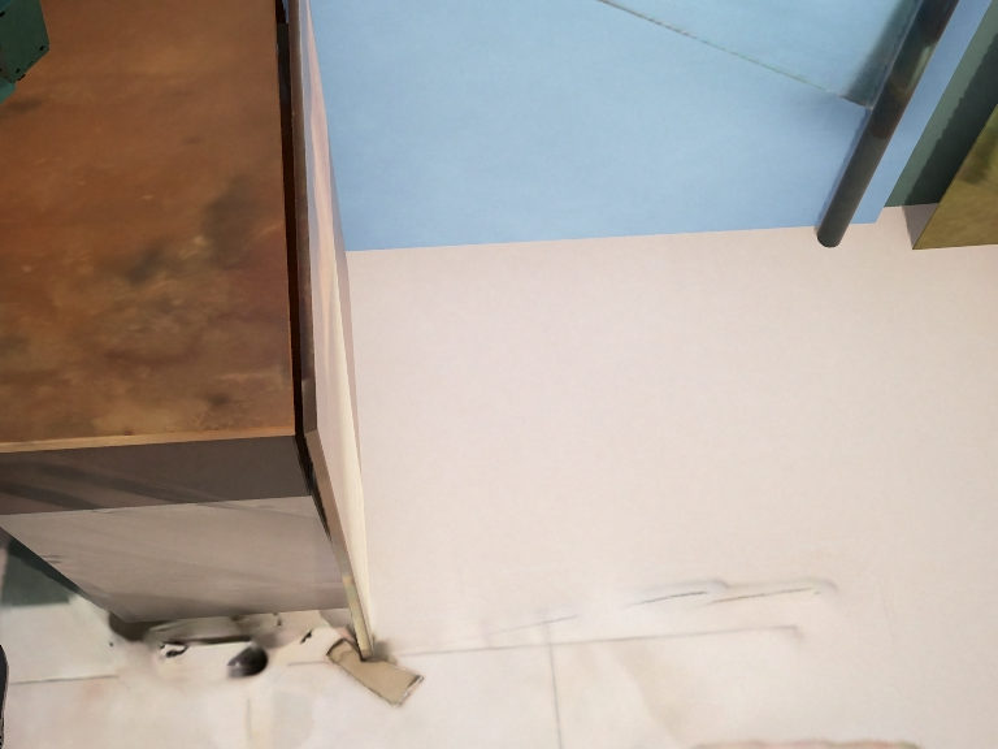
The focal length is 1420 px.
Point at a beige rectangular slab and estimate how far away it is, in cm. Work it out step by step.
Location: (395, 680)
Edges: (335, 640), (407, 692)
Apparent size = sqrt((407 - 335)^2 + (692 - 640)^2) = 89 px
Real size ≈ 11.5 cm
Distance = focal length * real size / apparent size = 1420 * 11.5 / 89 = 183.5 cm
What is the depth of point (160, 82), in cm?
127.6
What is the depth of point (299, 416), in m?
1.249
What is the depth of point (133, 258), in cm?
120.3
